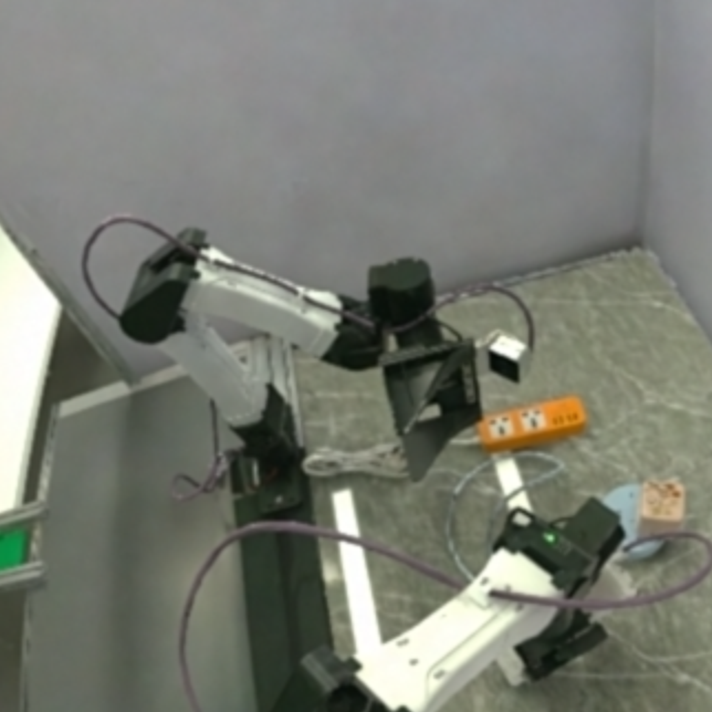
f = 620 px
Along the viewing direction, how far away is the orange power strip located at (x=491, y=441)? ~887 millimeters
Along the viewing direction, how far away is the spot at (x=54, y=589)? ~944 millimeters
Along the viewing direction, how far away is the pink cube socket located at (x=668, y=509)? ~688 millimeters
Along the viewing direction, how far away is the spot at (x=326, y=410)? ~1046 millimeters
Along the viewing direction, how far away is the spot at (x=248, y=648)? ~797 millimeters
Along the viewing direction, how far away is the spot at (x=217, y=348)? ~783 millimeters
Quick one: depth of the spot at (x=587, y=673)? ~665 millimeters
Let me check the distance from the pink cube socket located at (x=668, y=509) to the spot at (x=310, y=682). ~540 millimeters
